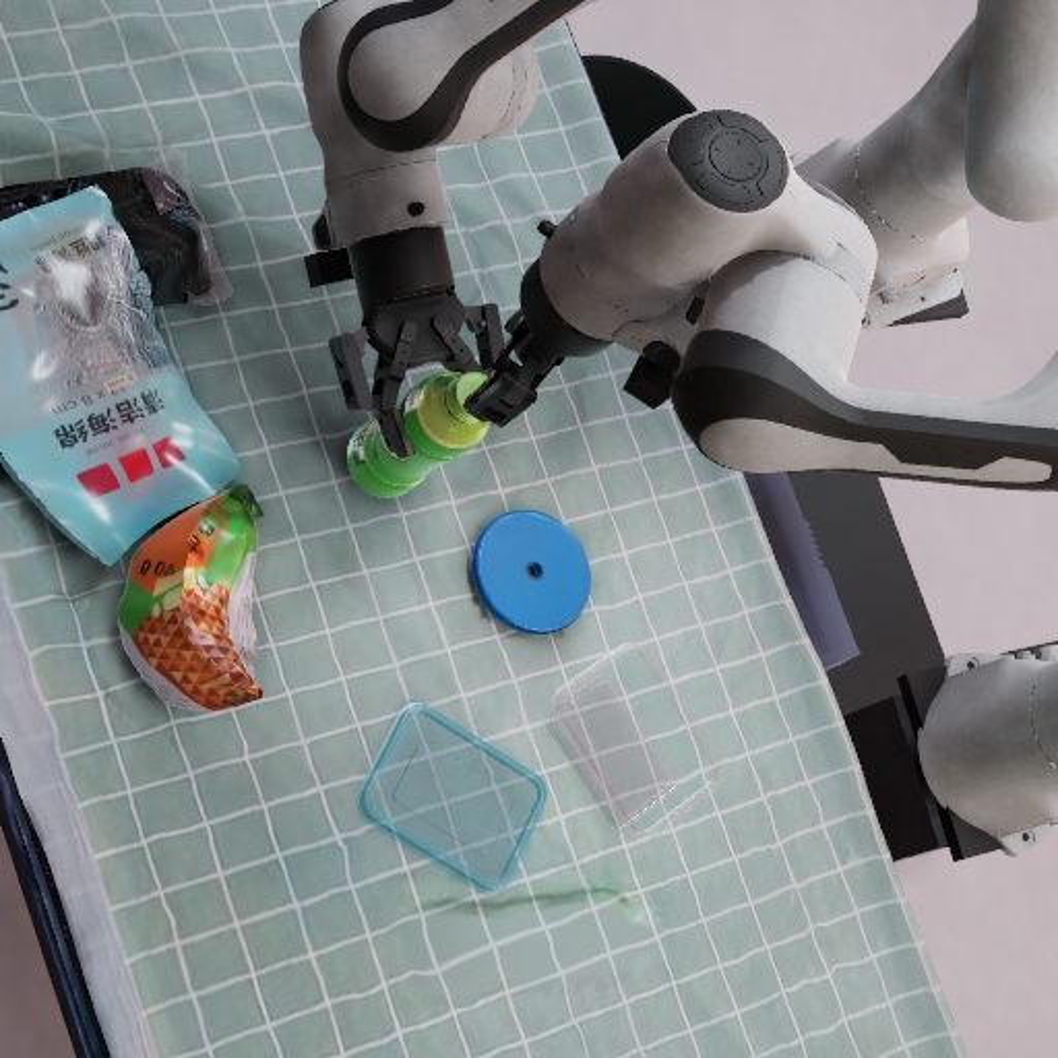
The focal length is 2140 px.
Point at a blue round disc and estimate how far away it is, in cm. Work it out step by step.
Pixel: (525, 530)
Edges: (531, 510), (531, 634)
Span in the image = 634 - 510 = 124 px
Actual span ~ 10.8 cm
Depth = focal length * actual span / span in the image = 2140 * 10.8 / 124 = 186.4 cm
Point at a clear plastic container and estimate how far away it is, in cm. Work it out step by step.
Pixel: (656, 761)
Edges: (583, 669), (680, 818)
Span in the image = sqrt((680 - 583)**2 + (818 - 669)**2) = 178 px
Actual span ~ 14.2 cm
Depth = focal length * actual span / span in the image = 2140 * 14.2 / 178 = 170.7 cm
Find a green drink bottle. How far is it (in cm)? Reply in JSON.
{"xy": [437, 428], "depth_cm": 160.0}
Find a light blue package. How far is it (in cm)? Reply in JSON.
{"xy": [67, 323], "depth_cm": 164.3}
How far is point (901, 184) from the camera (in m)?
1.845
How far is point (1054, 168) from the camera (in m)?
1.666
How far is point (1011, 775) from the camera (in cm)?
183.0
